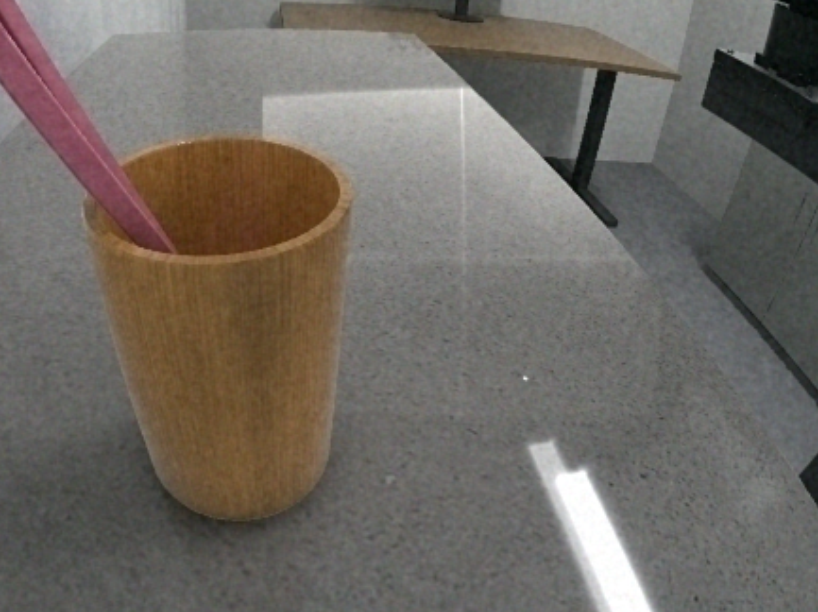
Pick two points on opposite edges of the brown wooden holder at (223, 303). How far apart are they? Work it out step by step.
True size ≈ 7.4 cm
Opposite edges: (106, 315), (339, 337)
Apparent size = sqrt((339 - 106)^2 + (337 - 315)^2) = 234 px
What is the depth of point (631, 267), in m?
0.379
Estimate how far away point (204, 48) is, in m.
0.822
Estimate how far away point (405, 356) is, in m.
0.294
